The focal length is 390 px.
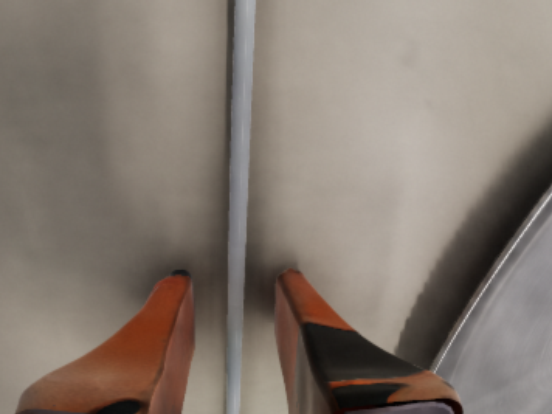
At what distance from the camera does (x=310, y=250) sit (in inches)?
4.71

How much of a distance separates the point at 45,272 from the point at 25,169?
36 millimetres

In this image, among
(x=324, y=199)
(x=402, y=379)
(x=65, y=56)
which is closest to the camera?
(x=402, y=379)

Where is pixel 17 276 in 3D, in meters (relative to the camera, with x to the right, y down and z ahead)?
(-0.089, 0.025, 0.114)

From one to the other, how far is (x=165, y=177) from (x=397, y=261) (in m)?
0.08

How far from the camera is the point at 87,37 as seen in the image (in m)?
0.09

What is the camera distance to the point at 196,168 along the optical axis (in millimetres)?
106

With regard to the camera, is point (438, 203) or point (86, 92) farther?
point (438, 203)

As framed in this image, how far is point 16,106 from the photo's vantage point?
3.66 inches

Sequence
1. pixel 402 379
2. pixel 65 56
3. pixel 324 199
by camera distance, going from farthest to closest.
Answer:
1. pixel 324 199
2. pixel 65 56
3. pixel 402 379

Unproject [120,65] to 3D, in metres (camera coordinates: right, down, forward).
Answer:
(-0.041, -0.038, 0.093)

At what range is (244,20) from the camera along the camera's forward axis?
0.284 ft

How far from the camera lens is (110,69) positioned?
3.66 inches

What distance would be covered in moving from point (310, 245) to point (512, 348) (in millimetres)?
115

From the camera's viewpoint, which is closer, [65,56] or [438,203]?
[65,56]

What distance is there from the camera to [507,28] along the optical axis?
0.10 meters

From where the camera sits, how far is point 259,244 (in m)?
0.12

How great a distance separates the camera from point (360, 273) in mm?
125

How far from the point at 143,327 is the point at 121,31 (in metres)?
0.07

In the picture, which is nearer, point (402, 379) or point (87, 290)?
point (402, 379)

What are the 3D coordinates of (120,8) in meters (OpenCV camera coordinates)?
(-0.040, -0.052, 0.087)

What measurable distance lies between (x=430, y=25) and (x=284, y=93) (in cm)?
4.7
